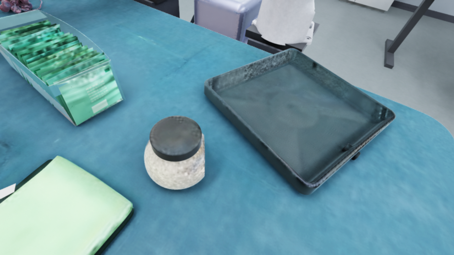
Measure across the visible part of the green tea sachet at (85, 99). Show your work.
Physical span ≈ 4.8 cm
Opposite edges: (72, 100), (103, 98)
Span in the image = sqrt((103 - 72)^2 + (100 - 98)^2) = 31 px
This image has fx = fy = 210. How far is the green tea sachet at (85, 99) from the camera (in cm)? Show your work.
Depth = focal length * physical span / span in the image = 210 * 4.8 / 31 = 32.5 cm
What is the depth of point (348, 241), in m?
0.290
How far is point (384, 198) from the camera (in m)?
0.337
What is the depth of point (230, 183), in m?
0.326
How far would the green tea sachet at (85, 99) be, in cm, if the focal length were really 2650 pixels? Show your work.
Depth = focal length * physical span / span in the image = 2650 * 4.8 / 31 = 410.3 cm
